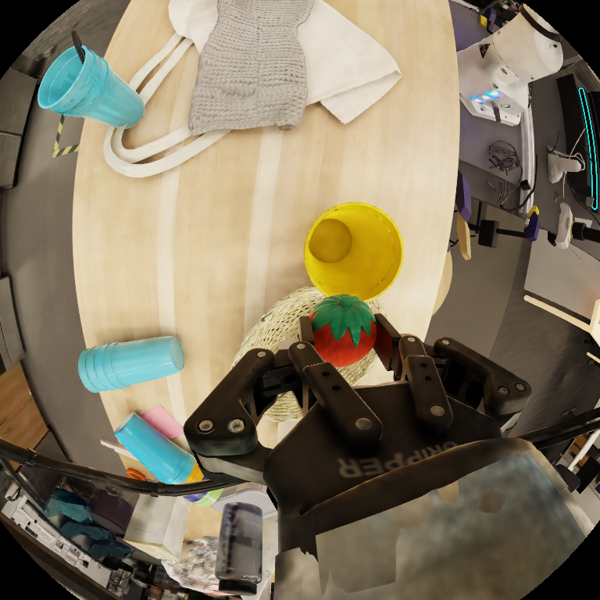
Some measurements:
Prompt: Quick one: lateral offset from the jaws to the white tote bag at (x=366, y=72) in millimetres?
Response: right 67 mm

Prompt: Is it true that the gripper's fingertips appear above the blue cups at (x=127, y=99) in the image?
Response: no

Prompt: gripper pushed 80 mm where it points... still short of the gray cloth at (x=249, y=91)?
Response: yes

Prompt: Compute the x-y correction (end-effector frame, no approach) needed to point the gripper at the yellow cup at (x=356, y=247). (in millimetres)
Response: right 49 mm / up 32 mm

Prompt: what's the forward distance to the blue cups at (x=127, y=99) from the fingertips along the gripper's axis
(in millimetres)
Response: 122 mm

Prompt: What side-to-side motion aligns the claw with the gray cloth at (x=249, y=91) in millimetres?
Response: left 82 mm

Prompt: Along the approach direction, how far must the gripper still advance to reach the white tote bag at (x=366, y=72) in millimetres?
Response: 168 mm

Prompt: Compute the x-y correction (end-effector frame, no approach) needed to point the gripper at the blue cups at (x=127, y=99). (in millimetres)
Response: left 234 mm / up 240 mm

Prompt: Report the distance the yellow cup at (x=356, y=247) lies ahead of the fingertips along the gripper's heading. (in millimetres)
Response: 156 mm

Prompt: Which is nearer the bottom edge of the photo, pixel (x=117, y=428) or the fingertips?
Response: pixel (x=117, y=428)

